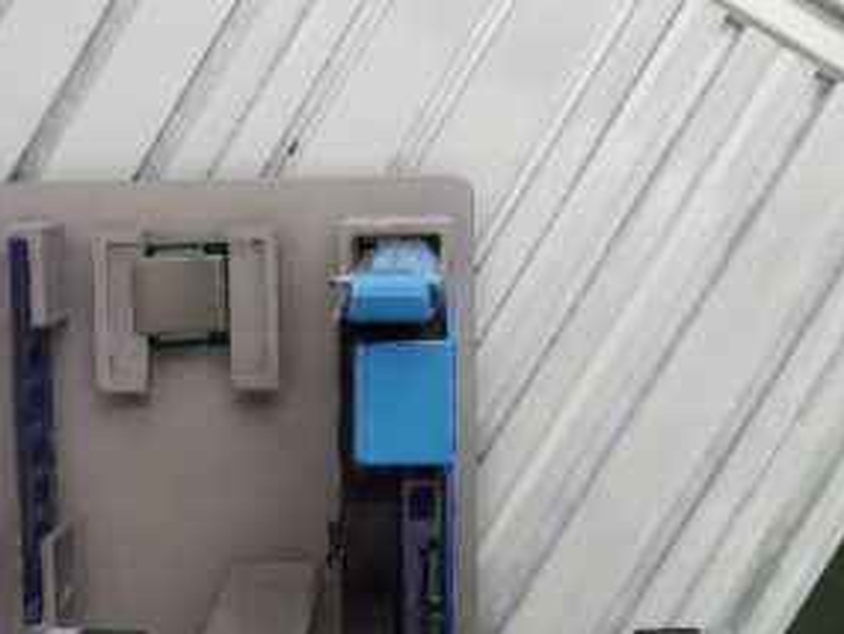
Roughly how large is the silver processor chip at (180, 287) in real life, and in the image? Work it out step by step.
True size: about 3.7 cm
Edges: (178, 243), (183, 346)
Apparent size = sqrt((183 - 178)^2 + (346 - 243)^2) = 103 px
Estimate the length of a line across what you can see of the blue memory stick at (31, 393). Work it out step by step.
True size: about 13.1 cm
Edges: (26, 239), (40, 610)
Apparent size = sqrt((40 - 26)^2 + (610 - 239)^2) = 371 px
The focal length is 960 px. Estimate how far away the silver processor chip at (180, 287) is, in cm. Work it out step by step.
Distance = focal length * true size / apparent size = 960 * 3.7 / 103 = 34.5 cm
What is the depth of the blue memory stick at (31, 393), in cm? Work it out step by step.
Distance = focal length * true size / apparent size = 960 * 13.1 / 371 = 33.9 cm
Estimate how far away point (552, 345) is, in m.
0.364
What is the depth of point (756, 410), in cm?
36.6
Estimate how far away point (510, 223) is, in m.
0.360
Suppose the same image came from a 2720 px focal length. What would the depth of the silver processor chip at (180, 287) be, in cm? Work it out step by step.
Distance = focal length * true size / apparent size = 2720 * 3.7 / 103 = 97.7 cm
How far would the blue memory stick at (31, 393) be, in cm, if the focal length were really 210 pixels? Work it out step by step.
Distance = focal length * true size / apparent size = 210 * 13.1 / 371 = 7.4 cm
